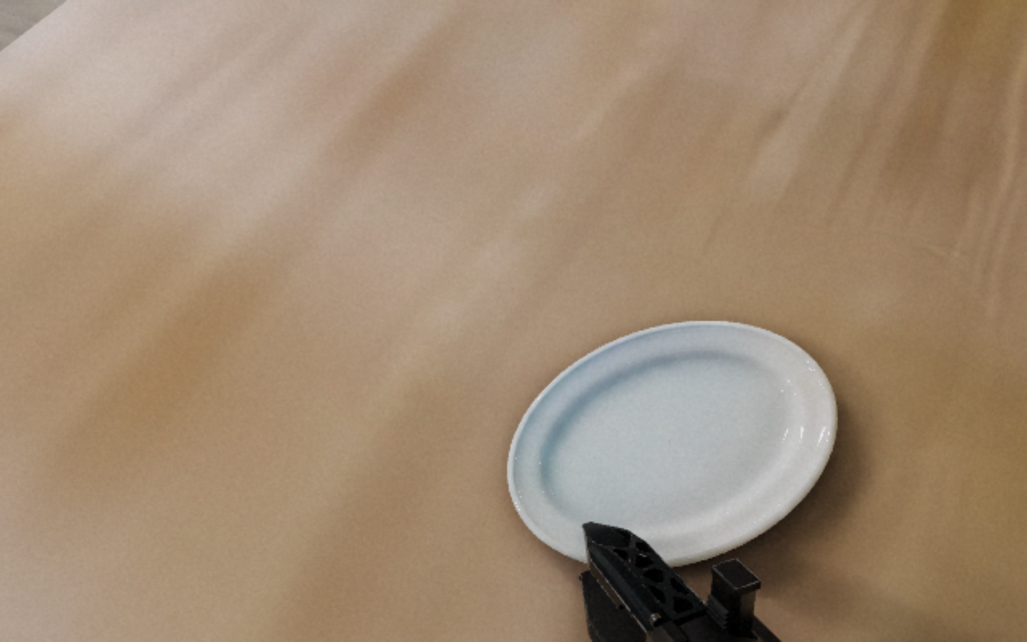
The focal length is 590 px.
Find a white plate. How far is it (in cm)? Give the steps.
Pixel: (694, 403)
Edge pixels: (511, 498), (832, 391)
Span in the image = √((832 - 511)² + (498 - 391)²) = 338 px
True span ≈ 17.7 cm
Depth = focal length · true span / span in the image = 590 · 17.7 / 338 = 30.9 cm
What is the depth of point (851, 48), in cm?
45.7
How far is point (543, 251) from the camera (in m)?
0.42
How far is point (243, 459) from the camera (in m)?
0.38
